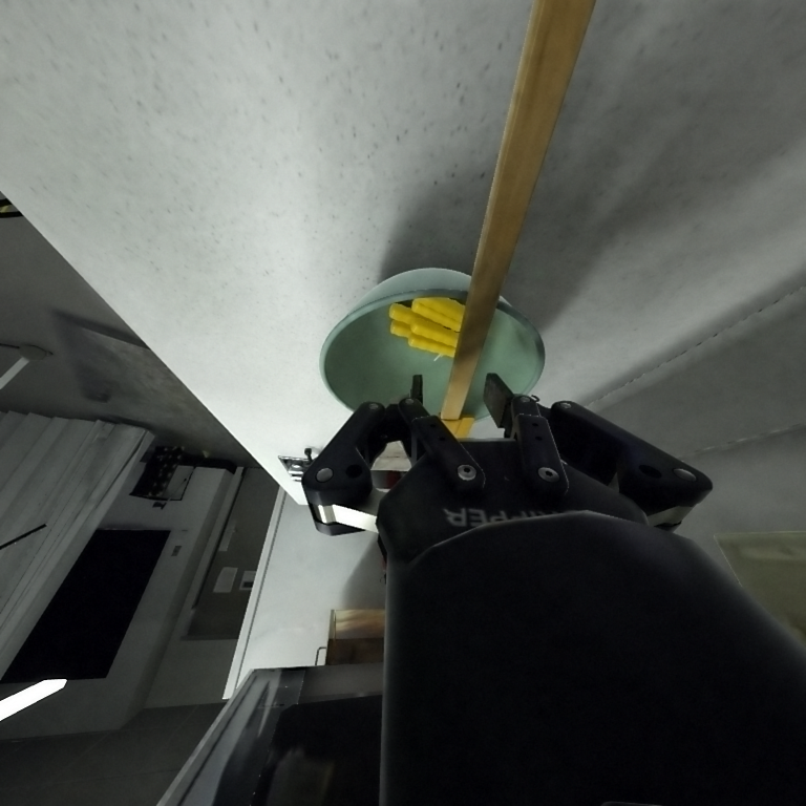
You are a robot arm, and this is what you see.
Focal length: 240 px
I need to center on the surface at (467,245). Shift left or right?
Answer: My answer: right.
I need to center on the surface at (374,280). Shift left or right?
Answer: My answer: left.
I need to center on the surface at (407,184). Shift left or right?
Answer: My answer: left.
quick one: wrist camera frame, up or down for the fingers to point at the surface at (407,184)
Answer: Head up to aim at the surface at (407,184).
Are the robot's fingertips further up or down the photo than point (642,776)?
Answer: In the photo, the robot's fingertips appear further up.
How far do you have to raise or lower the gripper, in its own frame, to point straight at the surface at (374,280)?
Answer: Shift 0.062 m up.
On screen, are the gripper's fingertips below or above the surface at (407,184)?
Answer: In the image, the gripper's fingertips are below the surface at (407,184).
